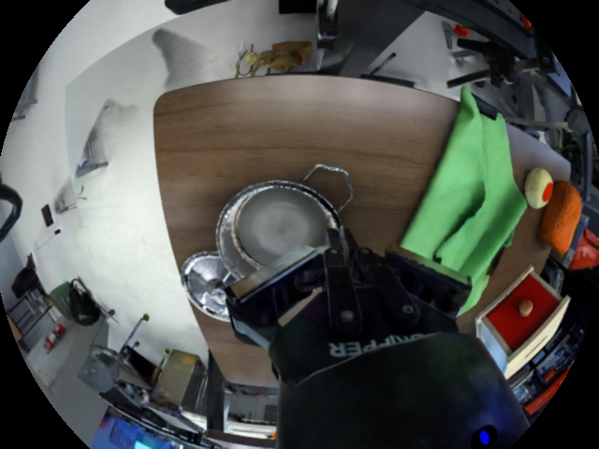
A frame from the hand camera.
- Quick one: depth of the wooden box near (505, 320)? Round it.
- 19 cm.
- What is the distance between the camera and the silver pot near (275, 219)? Round it.
- 18 cm.
- Out of the green cloth near (457, 238) and the surface at (120, 242), which is closer in?
- The green cloth near (457, 238).
- Which is farther out, the surface at (113, 145) or the yellow plush near (535, 192)?
- The surface at (113, 145).
- Find the real distance, not the image one, between the wooden box near (505, 320) and the yellow plush near (535, 192). Round it.
- 20 cm.
- Would you say the surface at (81, 197) is behind the surface at (274, 257), depth-wise, from the camera's view? (Y/N)
- Y.
- How much distance separates the camera from the surface at (250, 327)? Round it.
- 8 cm.
